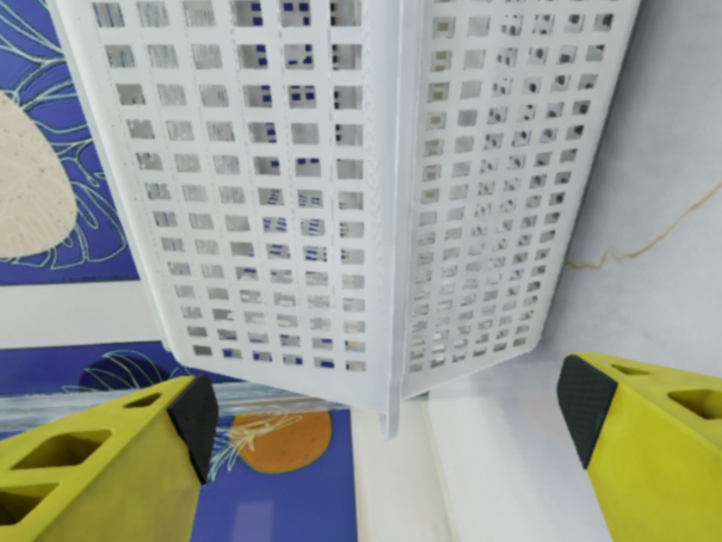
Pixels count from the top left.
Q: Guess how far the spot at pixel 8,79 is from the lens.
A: 43.0 cm
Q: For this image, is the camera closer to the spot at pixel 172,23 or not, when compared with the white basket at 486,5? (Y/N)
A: Y
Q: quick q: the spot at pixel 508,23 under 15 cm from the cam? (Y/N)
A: N
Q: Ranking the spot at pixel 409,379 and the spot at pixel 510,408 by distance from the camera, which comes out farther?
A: the spot at pixel 510,408
